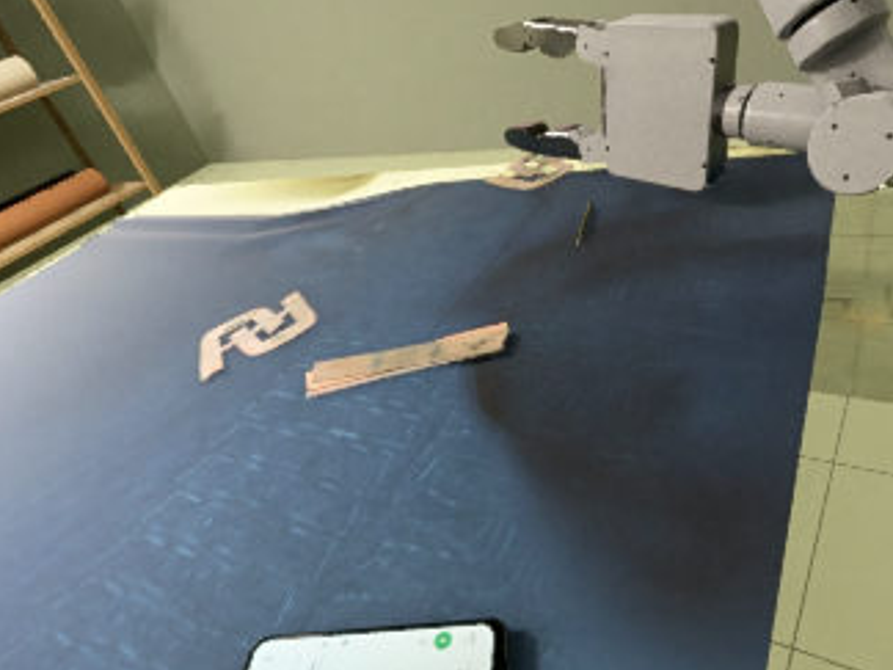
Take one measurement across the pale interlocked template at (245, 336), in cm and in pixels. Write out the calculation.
Physical size ≈ 12.9 cm
Endpoints: (201, 357), (310, 307)
Size in the image = √((310 - 201)² + (357 - 307)²) = 120 px
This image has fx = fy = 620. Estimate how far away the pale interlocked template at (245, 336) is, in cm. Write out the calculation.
Distance from the camera = focal length × physical size / size in the image = 620 × 12.9 / 120 = 66.7 cm
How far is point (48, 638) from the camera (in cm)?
43.0
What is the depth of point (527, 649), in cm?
33.8
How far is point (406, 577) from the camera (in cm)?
39.4
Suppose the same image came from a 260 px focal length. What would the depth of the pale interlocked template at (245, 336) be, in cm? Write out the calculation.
Distance from the camera = focal length × physical size / size in the image = 260 × 12.9 / 120 = 27.9 cm
